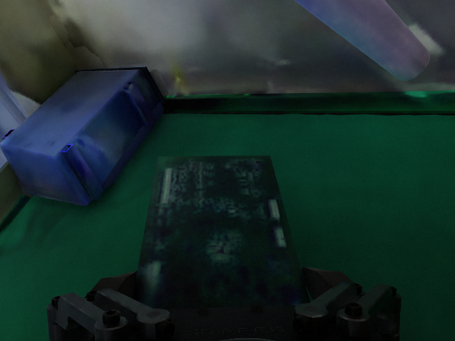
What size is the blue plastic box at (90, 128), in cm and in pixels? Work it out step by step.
Real span ≈ 23.2 cm
Edges: (23, 192), (150, 74)
Span in pixels = √((150 - 23)² + (192 - 74)²) = 173 px
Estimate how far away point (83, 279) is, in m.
0.386
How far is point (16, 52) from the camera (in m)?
0.496
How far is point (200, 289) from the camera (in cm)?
20.7
